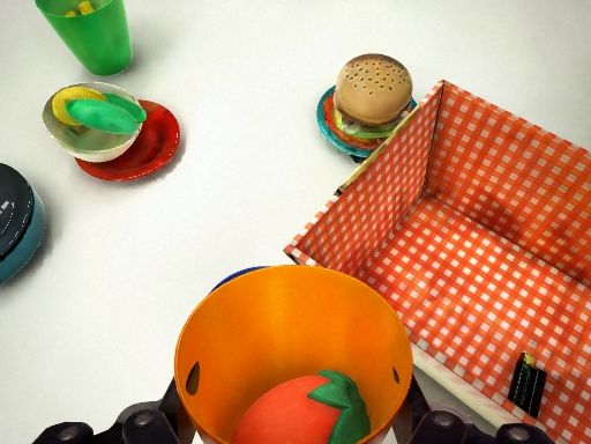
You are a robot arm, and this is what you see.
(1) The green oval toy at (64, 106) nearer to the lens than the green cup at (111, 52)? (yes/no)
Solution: Yes.
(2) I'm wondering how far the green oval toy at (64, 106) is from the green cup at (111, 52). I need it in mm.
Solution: It comes to 99 mm.
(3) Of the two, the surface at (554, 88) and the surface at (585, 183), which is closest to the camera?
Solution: The surface at (585, 183) sits closer.
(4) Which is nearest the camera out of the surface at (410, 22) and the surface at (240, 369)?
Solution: The surface at (240, 369) is closer to the camera.
